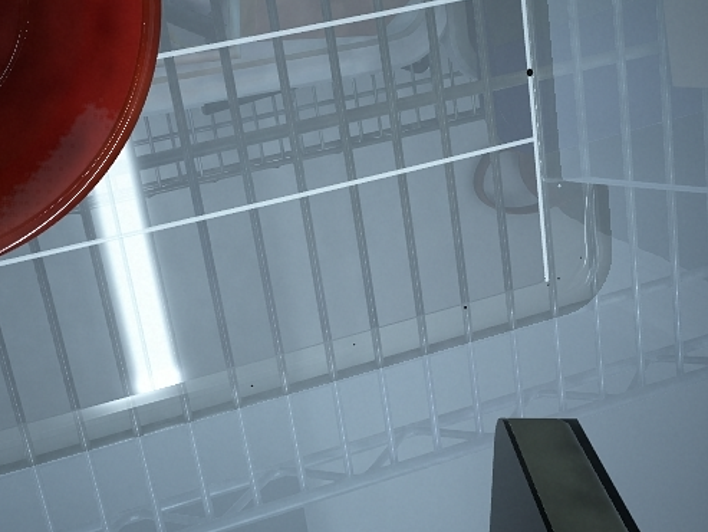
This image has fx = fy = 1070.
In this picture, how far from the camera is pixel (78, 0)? 13.3 in
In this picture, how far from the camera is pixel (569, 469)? 3.5 in
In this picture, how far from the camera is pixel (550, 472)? 3.5 in
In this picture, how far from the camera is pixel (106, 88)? 12.9 in
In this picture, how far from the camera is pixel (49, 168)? 13.0 in
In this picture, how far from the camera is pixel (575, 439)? 3.8 in
